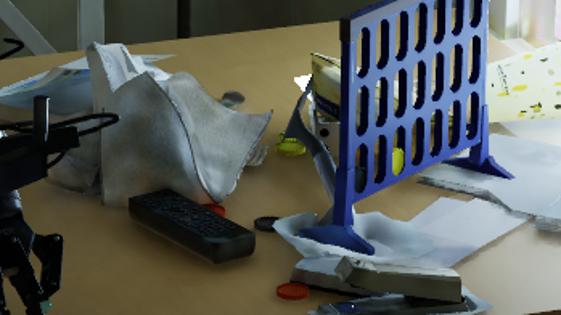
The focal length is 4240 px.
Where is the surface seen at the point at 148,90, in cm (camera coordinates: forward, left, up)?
(446.3, 13.9, 7.0)

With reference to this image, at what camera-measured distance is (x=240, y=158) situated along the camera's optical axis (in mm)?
4525

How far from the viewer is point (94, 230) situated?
4398 mm

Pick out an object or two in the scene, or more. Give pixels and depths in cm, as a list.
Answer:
- patterned paper cup [532, 97]: 469.6 cm

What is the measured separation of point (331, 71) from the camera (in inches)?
180.78

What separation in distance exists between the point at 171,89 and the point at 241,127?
0.100 m

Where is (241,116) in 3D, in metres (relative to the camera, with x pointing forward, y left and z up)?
(4.536, 0.041, 0.044)

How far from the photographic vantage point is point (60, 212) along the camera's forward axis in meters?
4.444

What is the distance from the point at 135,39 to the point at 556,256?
1.468 metres

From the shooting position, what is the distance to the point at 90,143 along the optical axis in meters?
4.496

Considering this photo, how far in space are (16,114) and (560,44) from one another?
60.8 centimetres

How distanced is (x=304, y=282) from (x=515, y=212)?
308 mm

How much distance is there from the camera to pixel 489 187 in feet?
14.809

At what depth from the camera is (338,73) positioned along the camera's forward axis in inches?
180.74

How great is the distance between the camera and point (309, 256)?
4.286m
